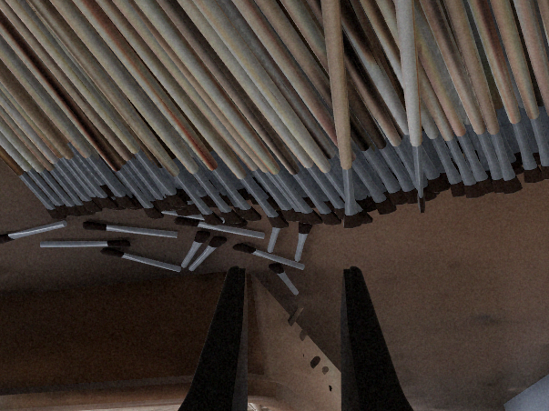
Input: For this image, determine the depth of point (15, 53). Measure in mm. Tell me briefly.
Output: Roughly 232 mm.
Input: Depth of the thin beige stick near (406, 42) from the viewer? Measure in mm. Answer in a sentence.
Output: It's roughly 199 mm from the lens.
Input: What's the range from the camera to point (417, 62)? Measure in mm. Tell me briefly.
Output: Roughly 208 mm from the viewpoint.
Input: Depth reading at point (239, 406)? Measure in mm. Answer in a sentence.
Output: It's about 133 mm away.
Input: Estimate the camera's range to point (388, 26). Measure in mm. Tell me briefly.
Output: 201 mm from the camera.
